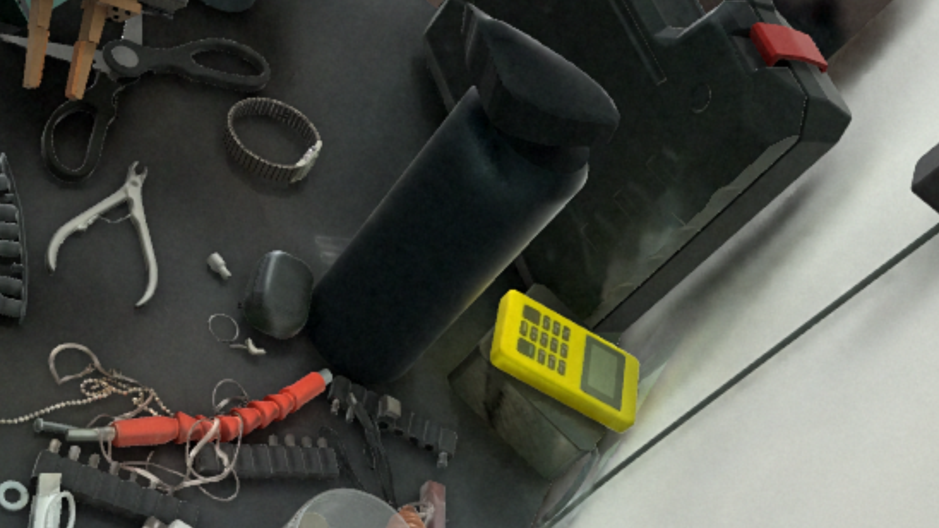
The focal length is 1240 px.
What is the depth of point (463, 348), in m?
0.858
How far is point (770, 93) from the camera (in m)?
0.736
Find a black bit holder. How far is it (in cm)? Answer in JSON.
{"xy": [143, 506], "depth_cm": 65.6}
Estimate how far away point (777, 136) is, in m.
0.736
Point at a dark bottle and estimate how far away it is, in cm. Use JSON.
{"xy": [364, 324], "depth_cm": 75.3}
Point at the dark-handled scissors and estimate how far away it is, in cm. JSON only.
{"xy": [125, 67], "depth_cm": 84.0}
